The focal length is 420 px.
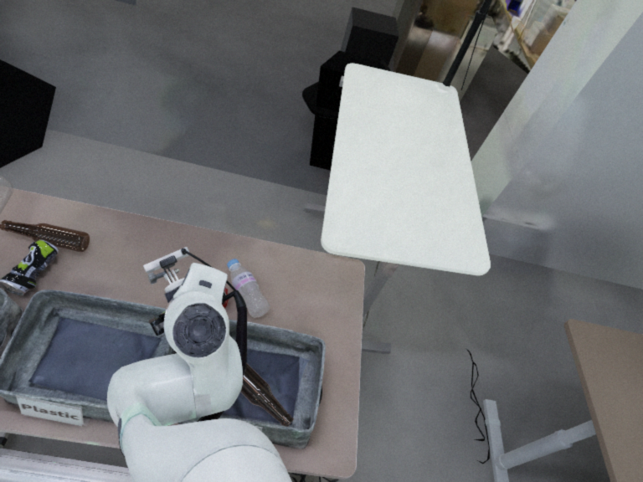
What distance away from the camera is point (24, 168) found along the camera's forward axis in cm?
224.4

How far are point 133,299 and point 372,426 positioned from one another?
1237 millimetres

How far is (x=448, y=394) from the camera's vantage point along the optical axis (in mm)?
1994

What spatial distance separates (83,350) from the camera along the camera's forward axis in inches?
36.21

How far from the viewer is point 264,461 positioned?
0.372 metres

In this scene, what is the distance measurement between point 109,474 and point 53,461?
0.400ft

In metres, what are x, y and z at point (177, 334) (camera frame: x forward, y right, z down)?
(0.550, -0.188, 0.122)

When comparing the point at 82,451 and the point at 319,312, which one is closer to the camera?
the point at 319,312

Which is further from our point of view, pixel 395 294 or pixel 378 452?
pixel 395 294

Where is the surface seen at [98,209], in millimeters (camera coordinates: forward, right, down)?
(1155, -611, -86)

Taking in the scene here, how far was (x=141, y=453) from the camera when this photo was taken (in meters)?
0.429

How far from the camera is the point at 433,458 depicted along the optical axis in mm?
1798

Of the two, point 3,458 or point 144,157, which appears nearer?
point 3,458

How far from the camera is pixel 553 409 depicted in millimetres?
2071

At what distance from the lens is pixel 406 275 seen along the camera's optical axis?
7.819 ft

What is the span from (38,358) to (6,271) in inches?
9.90

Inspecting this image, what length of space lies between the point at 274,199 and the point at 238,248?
4.470ft
